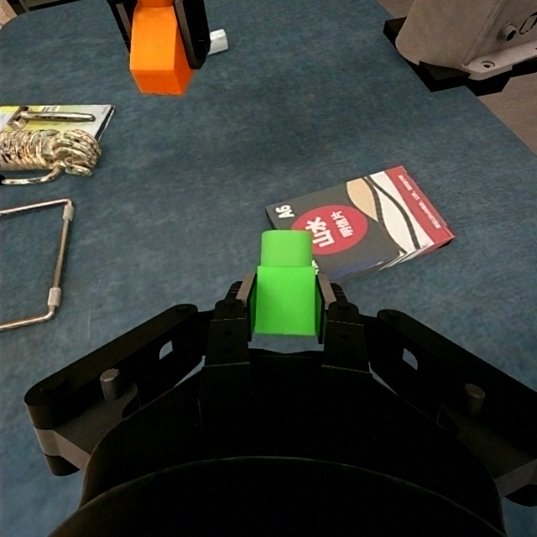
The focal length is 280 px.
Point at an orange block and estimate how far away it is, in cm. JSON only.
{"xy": [151, 44], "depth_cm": 18.2}
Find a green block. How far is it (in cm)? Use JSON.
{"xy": [290, 268], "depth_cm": 15.0}
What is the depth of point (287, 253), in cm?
15.2
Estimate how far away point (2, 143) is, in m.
0.34
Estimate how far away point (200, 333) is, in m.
0.11
